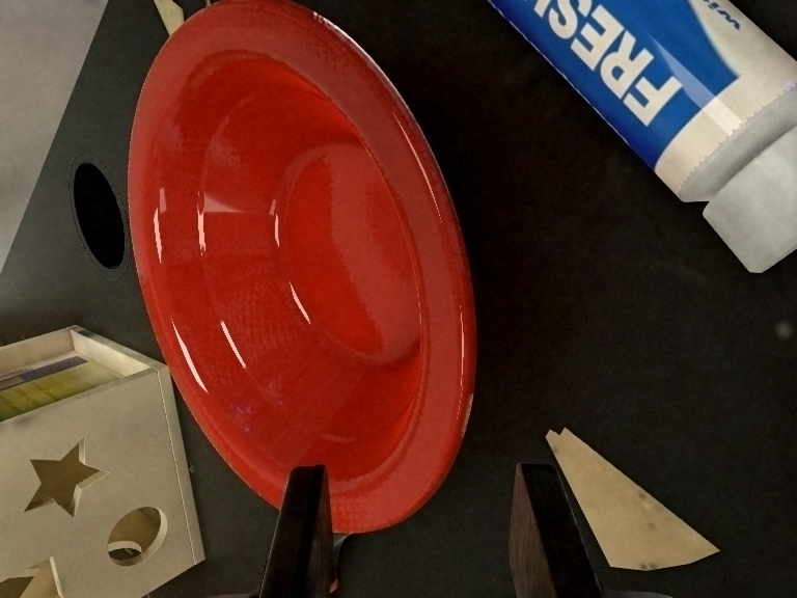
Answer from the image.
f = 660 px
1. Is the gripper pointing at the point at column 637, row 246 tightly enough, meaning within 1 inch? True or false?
False
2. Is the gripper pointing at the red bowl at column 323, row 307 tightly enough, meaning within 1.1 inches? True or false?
False
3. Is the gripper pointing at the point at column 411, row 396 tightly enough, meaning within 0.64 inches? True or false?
False
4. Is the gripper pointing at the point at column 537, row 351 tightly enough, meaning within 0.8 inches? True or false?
False
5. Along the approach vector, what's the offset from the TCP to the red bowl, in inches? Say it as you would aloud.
Six inches
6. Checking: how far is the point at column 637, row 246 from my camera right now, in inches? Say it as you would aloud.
Seven inches
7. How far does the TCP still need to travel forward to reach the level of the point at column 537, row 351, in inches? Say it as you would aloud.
Four inches
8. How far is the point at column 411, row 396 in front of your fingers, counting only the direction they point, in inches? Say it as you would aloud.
Four inches
